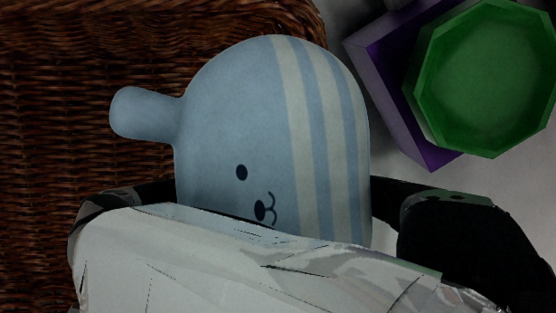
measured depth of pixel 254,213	16.1 centimetres.
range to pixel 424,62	23.6 centimetres.
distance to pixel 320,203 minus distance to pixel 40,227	-12.6 centimetres.
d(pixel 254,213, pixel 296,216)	1.3 centimetres.
